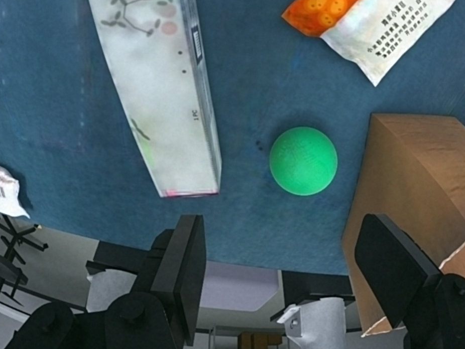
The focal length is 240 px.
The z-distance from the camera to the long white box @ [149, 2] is 10.5 centimetres.
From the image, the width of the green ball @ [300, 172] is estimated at 5.9 centimetres.
